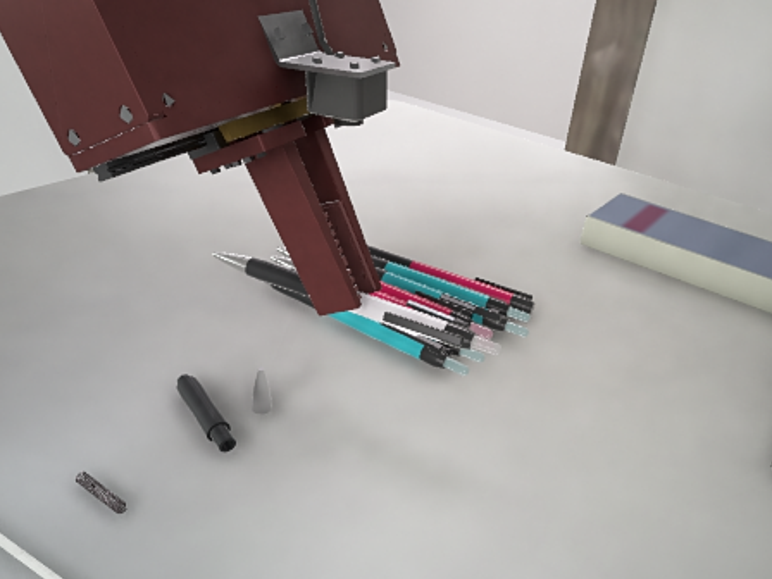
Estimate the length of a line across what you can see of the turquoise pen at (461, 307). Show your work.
Real size ≈ 9.2 cm
Edge pixels: (382, 276), (527, 334)
Apparent size = √((527 - 382)² + (334 - 276)²) = 156 px
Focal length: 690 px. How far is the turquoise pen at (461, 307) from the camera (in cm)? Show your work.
Depth = focal length · real size / apparent size = 690 · 9.2 / 156 = 40.7 cm
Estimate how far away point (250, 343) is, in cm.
34.1
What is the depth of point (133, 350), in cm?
32.5
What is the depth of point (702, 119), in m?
0.73
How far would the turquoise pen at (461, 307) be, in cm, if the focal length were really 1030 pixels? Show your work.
Depth = focal length · real size / apparent size = 1030 · 9.2 / 156 = 60.7 cm
